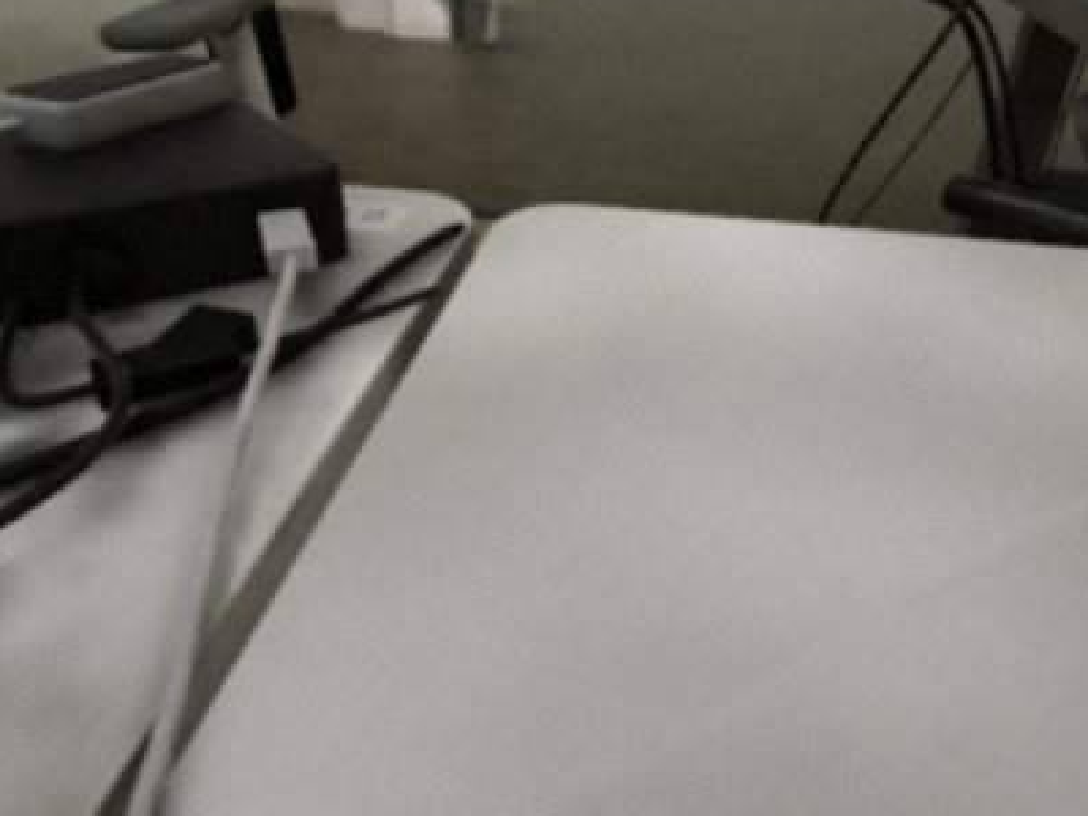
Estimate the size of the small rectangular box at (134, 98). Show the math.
Physical size ~ 8.2 cm
Opposite edges: (22, 123), (225, 79)
Size in the image = sqrt((225 - 22)**2 + (123 - 79)**2) = 208 px
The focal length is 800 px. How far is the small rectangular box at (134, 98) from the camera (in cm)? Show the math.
Depth = focal length * physical size / size in the image = 800 * 8.2 / 208 = 31.5 cm
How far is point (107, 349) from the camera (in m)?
0.236
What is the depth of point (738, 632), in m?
0.178
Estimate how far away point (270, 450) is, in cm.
22.7
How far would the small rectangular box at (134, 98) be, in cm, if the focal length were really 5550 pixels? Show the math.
Depth = focal length * physical size / size in the image = 5550 * 8.2 / 208 = 218.8 cm
